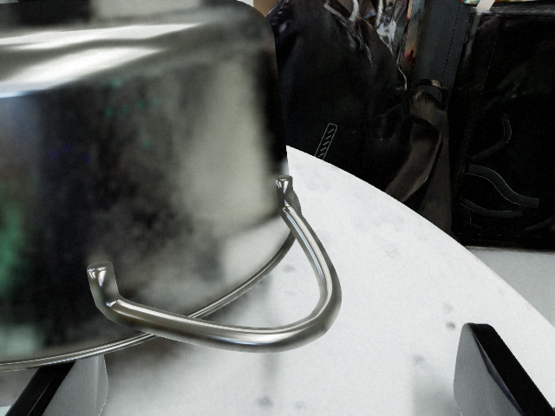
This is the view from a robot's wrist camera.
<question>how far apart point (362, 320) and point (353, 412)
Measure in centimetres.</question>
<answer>My estimate is 2.9 centimetres.</answer>
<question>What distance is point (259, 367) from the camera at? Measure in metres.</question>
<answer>Around 0.141 metres.</answer>
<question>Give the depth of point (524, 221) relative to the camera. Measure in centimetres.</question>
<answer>99.4 centimetres.</answer>
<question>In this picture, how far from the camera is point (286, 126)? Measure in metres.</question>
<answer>Estimated at 0.739 metres.</answer>
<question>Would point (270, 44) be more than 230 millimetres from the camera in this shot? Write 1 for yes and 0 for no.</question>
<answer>0</answer>
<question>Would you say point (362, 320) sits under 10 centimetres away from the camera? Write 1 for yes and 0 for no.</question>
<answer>0</answer>
